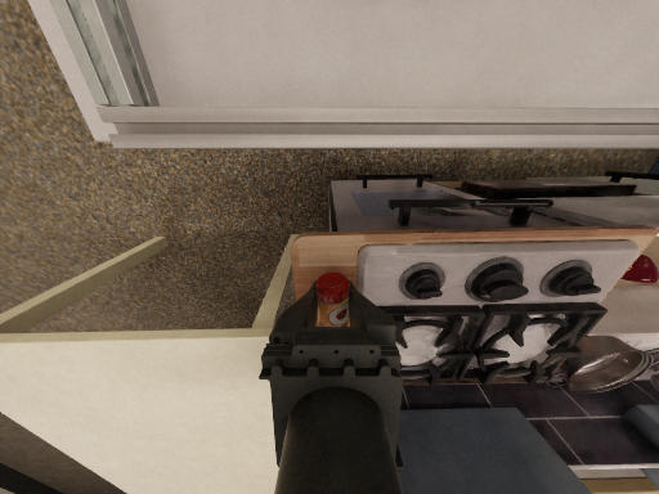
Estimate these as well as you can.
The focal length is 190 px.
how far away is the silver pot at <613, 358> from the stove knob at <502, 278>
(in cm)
29.2 cm
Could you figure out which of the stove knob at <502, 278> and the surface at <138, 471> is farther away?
the surface at <138, 471>
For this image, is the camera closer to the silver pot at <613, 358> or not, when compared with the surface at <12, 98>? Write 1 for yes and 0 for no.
1
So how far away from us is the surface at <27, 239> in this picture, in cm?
76.0 cm
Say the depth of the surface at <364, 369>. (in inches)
4.3 in
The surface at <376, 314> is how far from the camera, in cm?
13.7 cm
